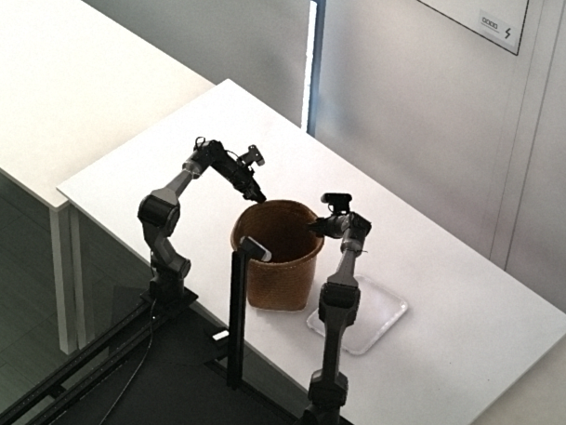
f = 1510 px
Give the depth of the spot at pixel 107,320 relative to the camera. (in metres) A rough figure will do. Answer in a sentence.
That's 5.2 m.
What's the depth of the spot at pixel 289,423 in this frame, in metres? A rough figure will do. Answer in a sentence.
Its depth is about 4.0 m.
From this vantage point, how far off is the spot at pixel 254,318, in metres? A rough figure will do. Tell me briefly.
Looks like 4.2 m.
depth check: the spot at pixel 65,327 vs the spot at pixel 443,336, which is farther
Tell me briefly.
The spot at pixel 65,327.
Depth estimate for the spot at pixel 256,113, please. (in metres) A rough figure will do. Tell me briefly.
4.9 m or so.
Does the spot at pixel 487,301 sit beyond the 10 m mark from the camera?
no
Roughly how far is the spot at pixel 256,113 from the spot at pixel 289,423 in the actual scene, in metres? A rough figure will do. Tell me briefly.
Looks like 1.2 m.
